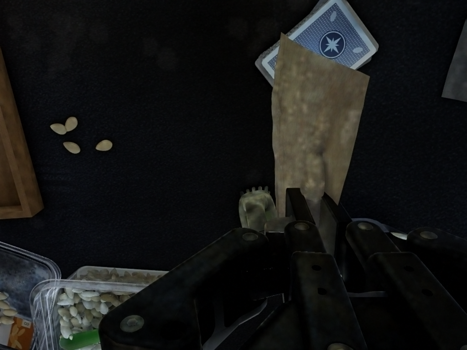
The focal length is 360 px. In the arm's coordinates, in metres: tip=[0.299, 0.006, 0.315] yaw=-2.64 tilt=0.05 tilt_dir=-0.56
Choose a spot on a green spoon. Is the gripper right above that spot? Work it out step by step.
Green spoon: pixel (82, 337)
Where the gripper would land: (274, 123)
Error right in the image ≈ -0.215 m
Error up in the image ≈ -0.234 m
Image right, in the arm's axes = (cos(yaw), sin(yaw)) = (cos(-2.64), sin(-2.64)) = (-0.877, -0.481)
Image up, in the arm's axes = (-sin(yaw), cos(yaw)) = (0.481, -0.877)
Move = error right × image right + error up × image up = -0.215 × (-0.877, -0.481) + (-0.234) × (0.481, -0.877) = (0.076, 0.309) m
Goal = tip + move = (0.299, 0.006) + (0.076, 0.309) = (0.375, 0.315) m
Distance to move = √(0.076² + 0.309²) = 0.318 m
Lined up (within 0.02 m)? 0.318 ≥ 0.02, so no
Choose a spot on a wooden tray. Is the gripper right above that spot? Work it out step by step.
Wooden tray: pixel (28, 188)
Where the gripper would land: (274, 123)
Error right in the image ≈ -0.263 m
Error up in the image ≈ -0.066 m
Image right, in the arm's axes = (cos(yaw), sin(yaw)) = (cos(-2.64), sin(-2.64)) = (-0.877, -0.481)
Image up, in the arm's axes = (-sin(yaw), cos(yaw)) = (0.481, -0.877)
Move = error right × image right + error up × image up = -0.263 × (-0.877, -0.481) + (-0.066) × (0.481, -0.877) = (0.199, 0.184) m
Goal = tip + move = (0.299, 0.006) + (0.199, 0.184) = (0.498, 0.190) m
Distance to move = √(0.199² + 0.184²) = 0.271 m
Lined up (within 0.02 m)? 0.271 ≥ 0.02, so no
